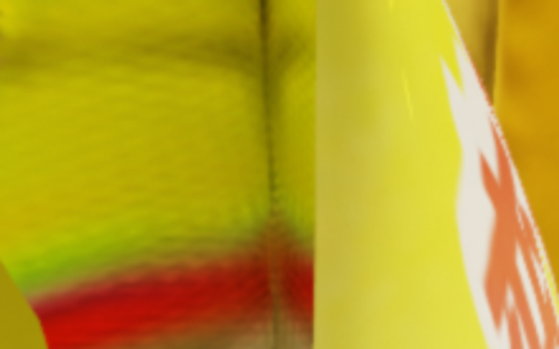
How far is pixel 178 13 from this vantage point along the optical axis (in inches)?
5.00

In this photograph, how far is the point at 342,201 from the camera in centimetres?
2.1

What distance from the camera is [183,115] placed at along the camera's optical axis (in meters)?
0.129

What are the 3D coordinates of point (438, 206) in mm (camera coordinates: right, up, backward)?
(5, -1, -40)

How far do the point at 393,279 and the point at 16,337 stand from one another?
0.047 ft

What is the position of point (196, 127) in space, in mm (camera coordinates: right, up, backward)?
(-10, 5, -130)

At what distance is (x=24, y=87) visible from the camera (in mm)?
123

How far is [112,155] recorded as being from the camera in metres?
0.127

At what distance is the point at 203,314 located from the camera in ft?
0.444

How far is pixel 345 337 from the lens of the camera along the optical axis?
0.021 meters

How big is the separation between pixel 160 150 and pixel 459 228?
3.50 inches

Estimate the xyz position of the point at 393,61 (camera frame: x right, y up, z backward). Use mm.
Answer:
(3, 3, -33)

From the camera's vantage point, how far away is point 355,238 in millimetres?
23

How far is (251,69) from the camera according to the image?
0.133 m
